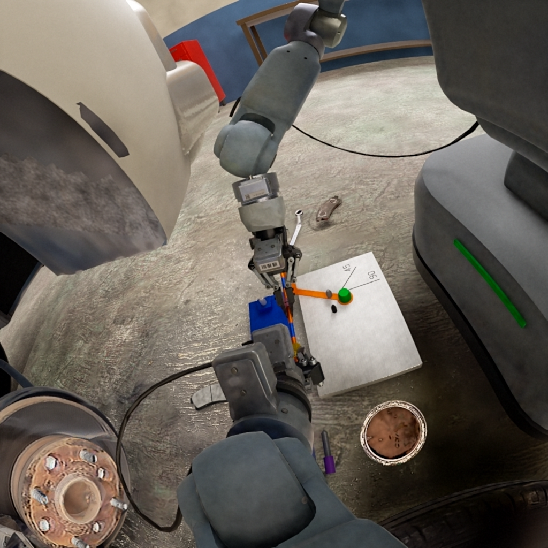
1. Where along the depth axis is the pipe bender at (351, 299), counting from the camera?
56.1cm.
2. Looking at this photo, what's the depth of the punch at (328, 466)?
36.9cm.
3. What's the straight distance from the pipe bender at (351, 299) over to pixel (214, 367)?
41.6cm.
